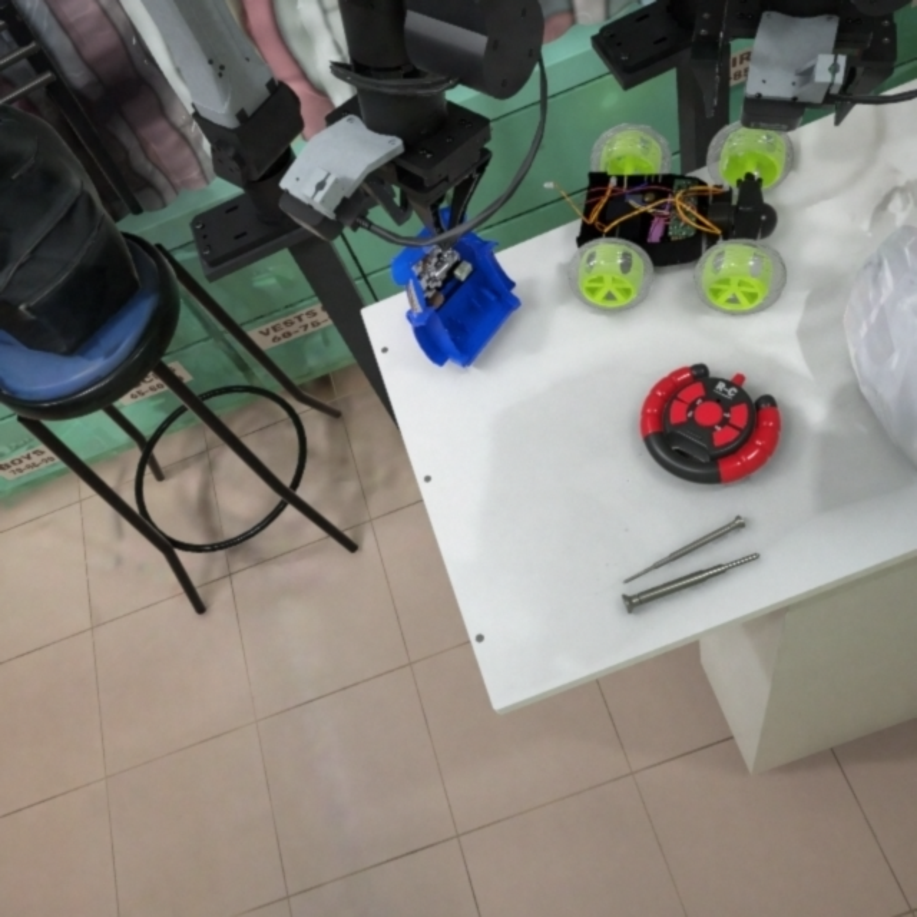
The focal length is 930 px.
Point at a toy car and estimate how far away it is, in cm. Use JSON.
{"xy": [634, 255], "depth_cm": 74.5}
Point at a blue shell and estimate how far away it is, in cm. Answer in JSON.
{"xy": [460, 314], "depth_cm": 80.7}
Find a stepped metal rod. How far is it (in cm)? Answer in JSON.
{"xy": [707, 540], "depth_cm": 68.5}
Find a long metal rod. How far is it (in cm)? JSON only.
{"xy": [687, 581], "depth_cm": 67.2}
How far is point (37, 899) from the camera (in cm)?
170.1
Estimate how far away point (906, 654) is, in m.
1.041
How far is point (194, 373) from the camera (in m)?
1.948
